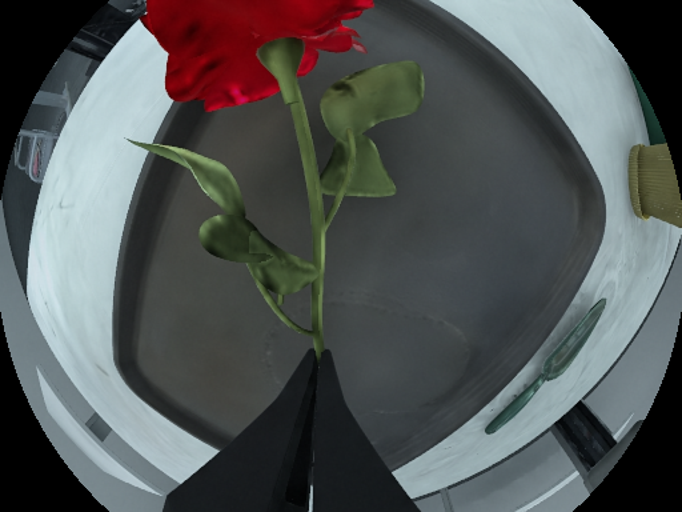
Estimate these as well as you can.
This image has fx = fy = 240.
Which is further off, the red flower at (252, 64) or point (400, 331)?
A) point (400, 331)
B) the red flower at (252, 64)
A
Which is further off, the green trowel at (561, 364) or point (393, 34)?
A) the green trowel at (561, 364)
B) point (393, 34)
A
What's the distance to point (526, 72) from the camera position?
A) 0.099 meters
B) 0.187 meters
A
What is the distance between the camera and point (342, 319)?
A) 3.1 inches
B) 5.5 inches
B
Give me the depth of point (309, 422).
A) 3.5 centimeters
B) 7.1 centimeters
B
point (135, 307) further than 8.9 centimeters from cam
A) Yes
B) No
A
